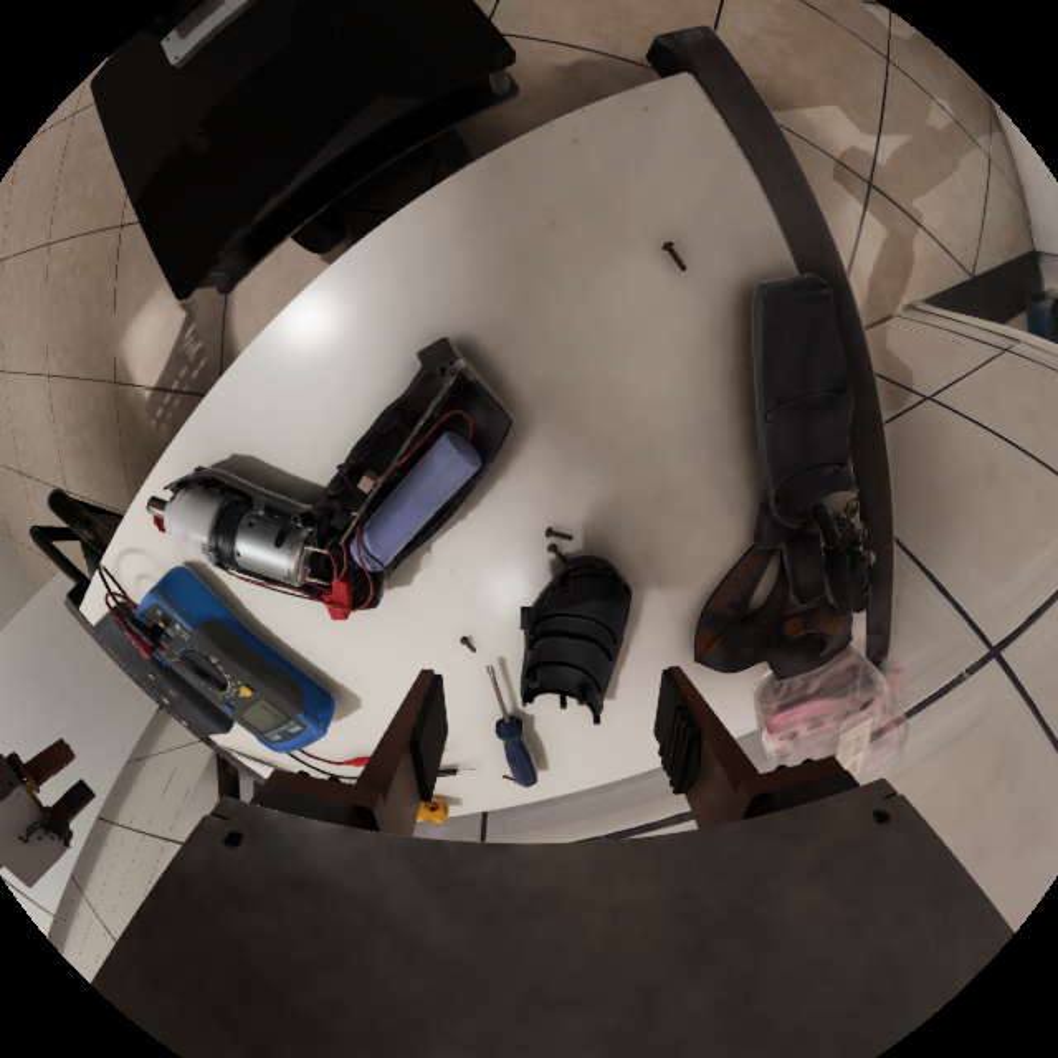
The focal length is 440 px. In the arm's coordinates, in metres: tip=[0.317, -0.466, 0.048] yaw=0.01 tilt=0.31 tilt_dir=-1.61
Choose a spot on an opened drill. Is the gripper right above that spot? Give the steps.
Opened drill: pixel (361, 521)
Going straight down, the gripper lands at: (548, 589)
Offset right in the image ≈ -0.085 m
Offset up in the image ≈ 0.030 m
Image right, in the arm's axes = (cos(yaw), sin(yaw)) = (cos(0.01), sin(0.01)) = (1.000, 0.010)
Image up, in the arm's axes = (-sin(yaw), cos(yaw)) = (-0.010, 1.000)
Move = offset right * image right + offset up * image up = -0.085 * (1.000, 0.010) + 0.030 * (-0.010, 1.000) = (-0.085, 0.029) m
New position = tip + move = (0.317, -0.466) + (-0.085, 0.029) = (0.232, -0.437) m
Length of the move = sqrt((-0.085)^2 + 0.029^2) = 0.090 m
Lined up (within 0.02 m)? 0.090 >= 0.02, so no
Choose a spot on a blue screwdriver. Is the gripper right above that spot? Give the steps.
Blue screwdriver: pixel (523, 754)
Going straight down, the gripper lands at: (548, 589)
Offset right in the image ≈ -0.012 m
Offset up in the image ≈ -0.139 m
Image right, in the arm's axes = (cos(yaw), sin(yaw)) = (cos(0.01), sin(0.01)) = (1.000, 0.010)
Image up, in the arm's axes = (-sin(yaw), cos(yaw)) = (-0.010, 1.000)
Move = offset right * image right + offset up * image up = -0.012 * (1.000, 0.010) + (-0.139) * (-0.010, 1.000) = (-0.011, -0.139) m
New position = tip + move = (0.317, -0.466) + (-0.011, -0.139) = (0.306, -0.605) m
Length of the move = sqrt((-0.011)^2 + (-0.139)^2) = 0.139 m
Lined up (within 0.02 m)? 0.139 >= 0.02, so no
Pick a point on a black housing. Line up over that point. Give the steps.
Black housing: pixel (559, 647)
Going straight down, the gripper lands at: (548, 589)
Offset right in the image ≈ 0.008 m
Offset up in the image ≈ -0.048 m
Image right, in the arm's axes = (cos(yaw), sin(yaw)) = (cos(0.01), sin(0.01)) = (1.000, 0.010)
Image up, in the arm's axes = (-sin(yaw), cos(yaw)) = (-0.010, 1.000)
Move = offset right * image right + offset up * image up = 0.008 * (1.000, 0.010) + (-0.048) * (-0.010, 1.000) = (0.008, -0.048) m
New position = tip + move = (0.317, -0.466) + (0.008, -0.048) = (0.325, -0.514) m
Length of the move = sqrt(0.008^2 + (-0.048)^2) = 0.049 m
Lined up already (within 0.02 m)? 0.049 >= 0.02, so no
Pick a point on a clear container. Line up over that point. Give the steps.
Clear container: pixel (769, 693)
Going straight down, the gripper lands at: (548, 589)
Offset right in the image ≈ 0.141 m
Offset up in the image ≈ -0.083 m
Image right, in the arm's axes = (cos(yaw), sin(yaw)) = (cos(0.01), sin(0.01)) = (1.000, 0.010)
Image up, in the arm's axes = (-sin(yaw), cos(yaw)) = (-0.010, 1.000)
Move = offset right * image right + offset up * image up = 0.141 * (1.000, 0.010) + (-0.083) * (-0.010, 1.000) = (0.142, -0.082) m
New position = tip + move = (0.317, -0.466) + (0.142, -0.082) = (0.459, -0.548) m
Length of the move = sqrt(0.142^2 + (-0.082)^2) = 0.164 m
Lined up already (within 0.02 m)? 0.164 >= 0.02, so no
